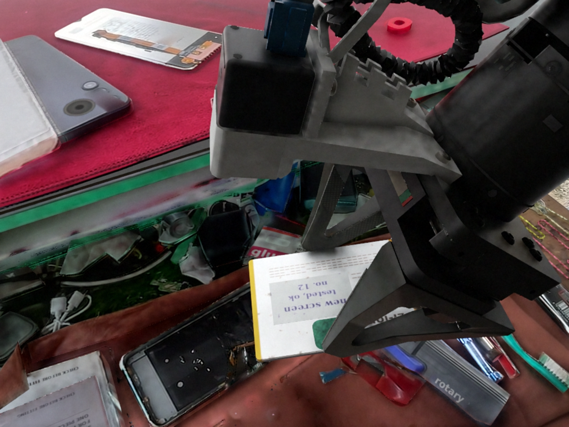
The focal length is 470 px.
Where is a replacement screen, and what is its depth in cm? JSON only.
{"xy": [183, 48], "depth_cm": 43.8}
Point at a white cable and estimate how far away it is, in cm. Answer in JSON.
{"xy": [61, 306], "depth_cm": 48.4}
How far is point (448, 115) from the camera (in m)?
0.18
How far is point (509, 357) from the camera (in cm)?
44.7
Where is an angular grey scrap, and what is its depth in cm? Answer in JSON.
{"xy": [74, 260], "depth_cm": 50.6}
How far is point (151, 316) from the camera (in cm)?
47.4
